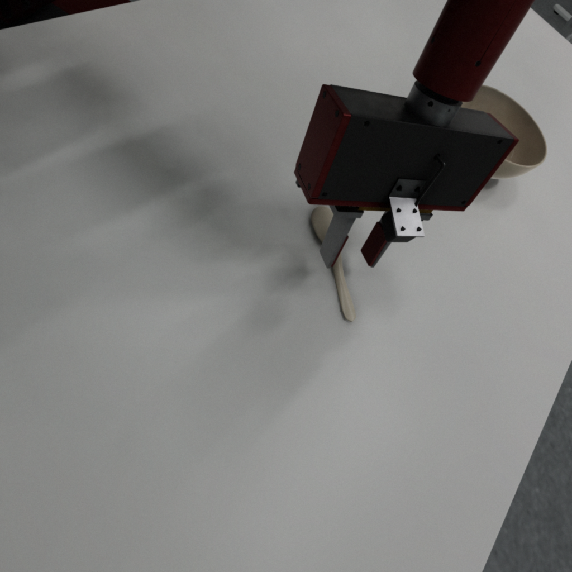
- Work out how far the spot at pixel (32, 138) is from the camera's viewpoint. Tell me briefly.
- Looks like 37.7 centimetres.
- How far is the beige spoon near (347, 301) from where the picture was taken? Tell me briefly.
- Close to 41.3 centimetres.
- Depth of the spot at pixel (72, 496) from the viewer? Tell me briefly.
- Around 27.3 centimetres.
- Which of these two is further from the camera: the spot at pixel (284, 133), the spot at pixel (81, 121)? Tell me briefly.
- The spot at pixel (284, 133) is farther.
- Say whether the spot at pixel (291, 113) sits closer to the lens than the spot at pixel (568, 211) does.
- Yes
